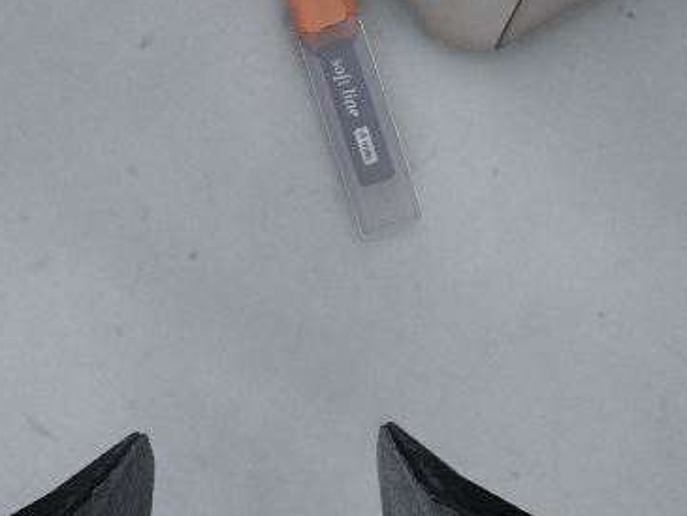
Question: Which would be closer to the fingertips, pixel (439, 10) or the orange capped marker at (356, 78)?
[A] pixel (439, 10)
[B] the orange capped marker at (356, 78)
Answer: [B] the orange capped marker at (356, 78)

